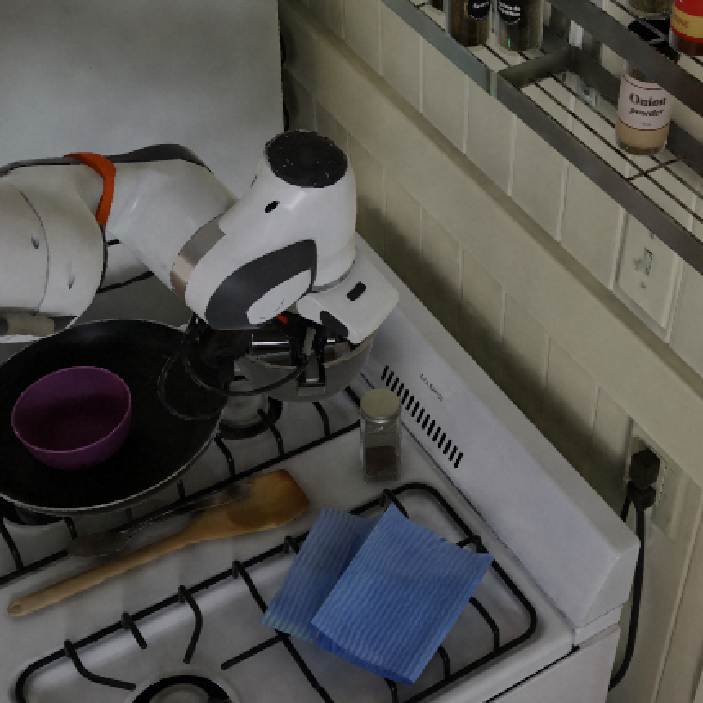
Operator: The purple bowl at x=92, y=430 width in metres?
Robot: 0.12 m.
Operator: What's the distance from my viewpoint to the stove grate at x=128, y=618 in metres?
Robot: 1.26 m.
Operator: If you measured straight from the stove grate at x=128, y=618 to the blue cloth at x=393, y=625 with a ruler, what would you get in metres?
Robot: 0.25 m.
